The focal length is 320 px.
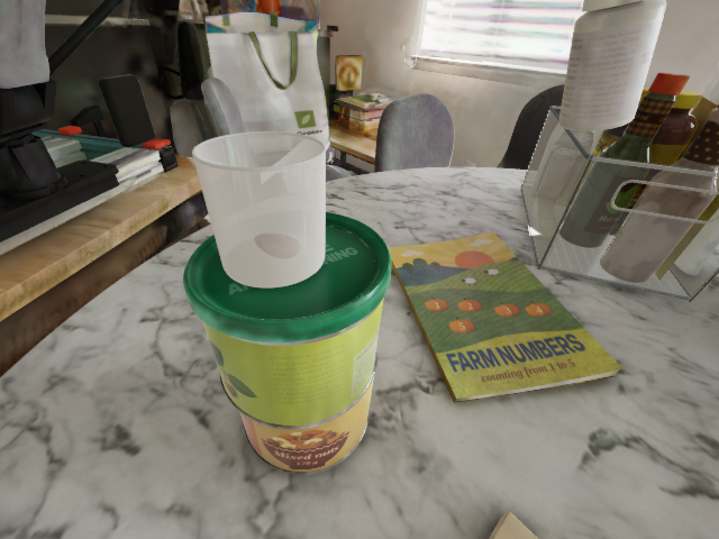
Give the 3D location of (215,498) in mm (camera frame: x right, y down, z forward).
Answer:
(-80, 126, 176)

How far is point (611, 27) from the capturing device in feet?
0.78

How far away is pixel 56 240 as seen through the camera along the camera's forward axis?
40.8 centimetres

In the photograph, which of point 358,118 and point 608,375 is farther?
point 358,118

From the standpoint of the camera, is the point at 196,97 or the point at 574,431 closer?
the point at 574,431

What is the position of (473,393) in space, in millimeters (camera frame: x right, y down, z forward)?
(80, 87, 233)

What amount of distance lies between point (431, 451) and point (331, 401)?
101 mm

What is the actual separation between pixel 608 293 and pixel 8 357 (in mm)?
654

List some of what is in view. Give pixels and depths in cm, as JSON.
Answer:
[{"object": "chair", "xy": [211, 89], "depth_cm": 85.4}, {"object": "clear organizer tray", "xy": [592, 222], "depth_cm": 32.4}, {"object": "picture book", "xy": [503, 325], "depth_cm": 28.5}, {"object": "can", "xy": [257, 385], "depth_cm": 12.9}, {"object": "round green lid", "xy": [279, 316], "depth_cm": 11.4}, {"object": "white scoop", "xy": [288, 185], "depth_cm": 10.3}]

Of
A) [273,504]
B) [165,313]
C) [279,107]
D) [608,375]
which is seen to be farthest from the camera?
[279,107]

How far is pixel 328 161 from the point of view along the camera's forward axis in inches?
59.42

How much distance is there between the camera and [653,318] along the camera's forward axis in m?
0.32

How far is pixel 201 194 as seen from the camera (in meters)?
0.62

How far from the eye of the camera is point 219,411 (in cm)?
21.5

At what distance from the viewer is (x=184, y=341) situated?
25.8 centimetres

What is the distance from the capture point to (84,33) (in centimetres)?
71.4

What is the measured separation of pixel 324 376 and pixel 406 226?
32.7 cm

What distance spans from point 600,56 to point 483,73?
1.53 m
